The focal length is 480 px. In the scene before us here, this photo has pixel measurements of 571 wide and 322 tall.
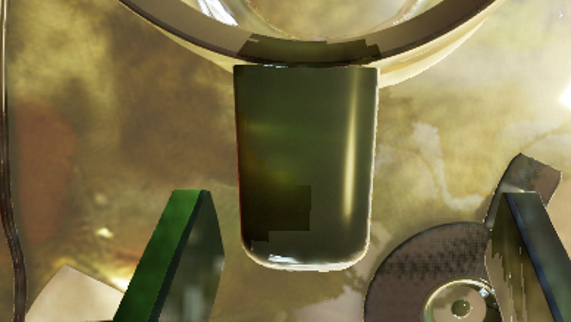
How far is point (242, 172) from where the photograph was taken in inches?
4.39

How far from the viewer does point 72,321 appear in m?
0.309

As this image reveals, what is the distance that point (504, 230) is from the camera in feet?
0.284

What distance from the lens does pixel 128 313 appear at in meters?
0.074

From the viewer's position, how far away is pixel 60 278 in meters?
0.303

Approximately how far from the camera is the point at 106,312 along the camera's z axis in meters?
0.305

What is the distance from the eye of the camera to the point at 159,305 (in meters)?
0.074

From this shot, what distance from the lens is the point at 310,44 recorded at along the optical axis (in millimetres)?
112

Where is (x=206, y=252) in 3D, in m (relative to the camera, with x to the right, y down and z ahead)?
(-0.014, 0.017, 0.094)

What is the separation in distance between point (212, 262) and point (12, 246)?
0.247m

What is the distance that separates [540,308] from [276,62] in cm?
7.0

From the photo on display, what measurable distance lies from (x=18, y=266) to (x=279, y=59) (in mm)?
262

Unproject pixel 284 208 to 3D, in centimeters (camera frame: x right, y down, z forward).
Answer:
(0.0, 1.1, 10.9)

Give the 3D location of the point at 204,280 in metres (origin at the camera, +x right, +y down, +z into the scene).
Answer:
(-0.015, 0.023, 0.093)

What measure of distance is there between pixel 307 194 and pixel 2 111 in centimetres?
23.6

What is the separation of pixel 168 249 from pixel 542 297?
0.061 meters

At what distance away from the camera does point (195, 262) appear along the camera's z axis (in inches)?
3.49
